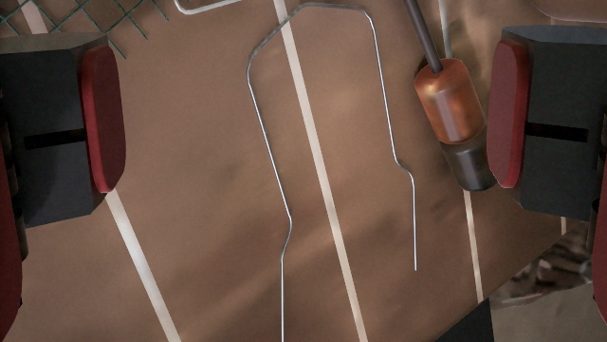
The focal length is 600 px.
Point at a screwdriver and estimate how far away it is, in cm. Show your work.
Pixel: (440, 85)
Edge pixels: (422, 104), (473, 83)
Span in the image = √((473 − 422)² + (104 − 83)²) = 55 px
Actual span ≈ 2.7 cm
Depth = focal length × actual span ÷ span in the image = 600 × 2.7 ÷ 55 = 29.5 cm
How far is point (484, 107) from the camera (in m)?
0.347
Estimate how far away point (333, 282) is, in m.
0.310
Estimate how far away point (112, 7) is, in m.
0.213
